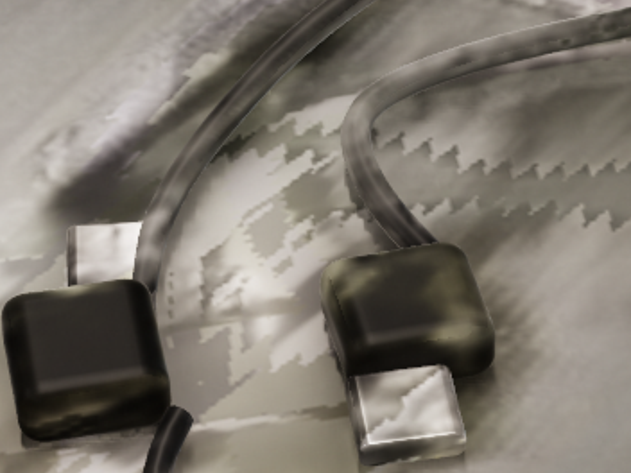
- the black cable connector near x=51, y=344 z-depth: 51.1 cm
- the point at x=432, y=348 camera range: 51.3 cm
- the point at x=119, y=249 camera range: 53.0 cm
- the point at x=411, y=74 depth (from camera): 54.8 cm
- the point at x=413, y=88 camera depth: 54.8 cm
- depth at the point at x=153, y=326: 51.5 cm
